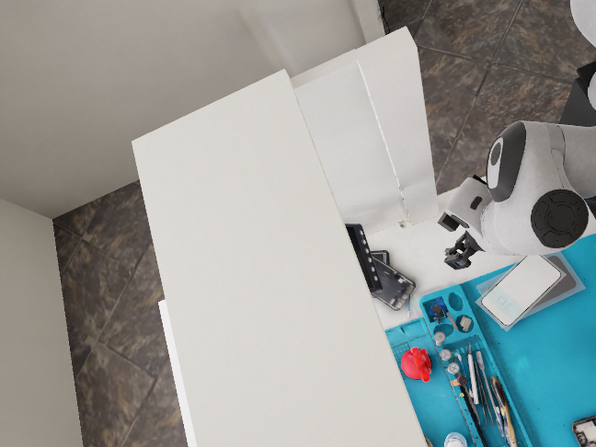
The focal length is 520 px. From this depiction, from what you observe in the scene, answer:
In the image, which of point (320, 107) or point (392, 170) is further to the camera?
point (392, 170)

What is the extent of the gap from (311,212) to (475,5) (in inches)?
76.27

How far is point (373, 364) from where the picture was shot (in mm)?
453

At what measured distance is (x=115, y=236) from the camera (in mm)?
2286

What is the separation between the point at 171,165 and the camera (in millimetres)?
572

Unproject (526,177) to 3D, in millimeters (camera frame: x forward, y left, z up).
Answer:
(661, -286, 57)

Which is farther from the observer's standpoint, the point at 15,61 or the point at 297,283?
the point at 15,61

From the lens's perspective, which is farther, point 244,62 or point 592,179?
point 244,62

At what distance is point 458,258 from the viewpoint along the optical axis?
859 mm

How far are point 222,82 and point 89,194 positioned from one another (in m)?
0.865

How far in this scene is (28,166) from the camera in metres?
2.009

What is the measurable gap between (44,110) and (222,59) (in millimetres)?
628

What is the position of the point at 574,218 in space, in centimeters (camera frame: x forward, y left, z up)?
(63.0, -32.8, 0.6)

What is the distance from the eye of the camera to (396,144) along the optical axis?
0.736m

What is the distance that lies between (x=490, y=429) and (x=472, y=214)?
0.436m

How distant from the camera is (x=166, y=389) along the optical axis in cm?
201.9

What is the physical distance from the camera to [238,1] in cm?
159.0
